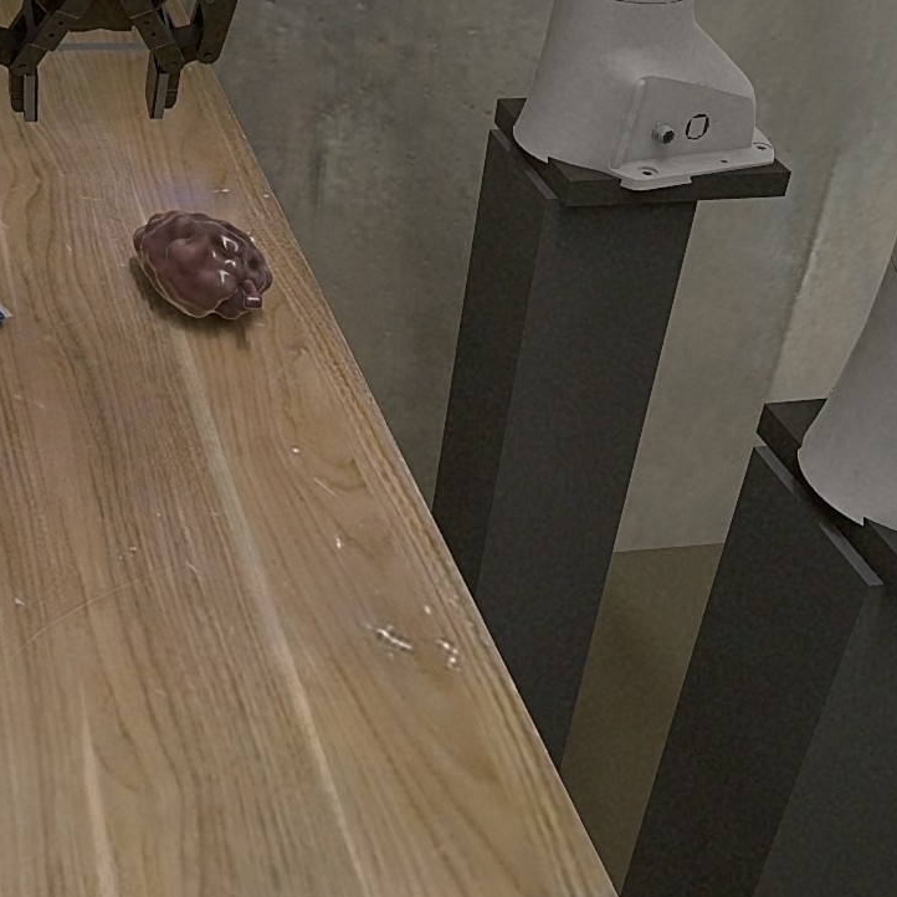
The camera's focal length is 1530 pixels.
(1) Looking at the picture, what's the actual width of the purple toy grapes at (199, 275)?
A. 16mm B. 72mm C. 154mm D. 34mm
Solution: B. 72mm
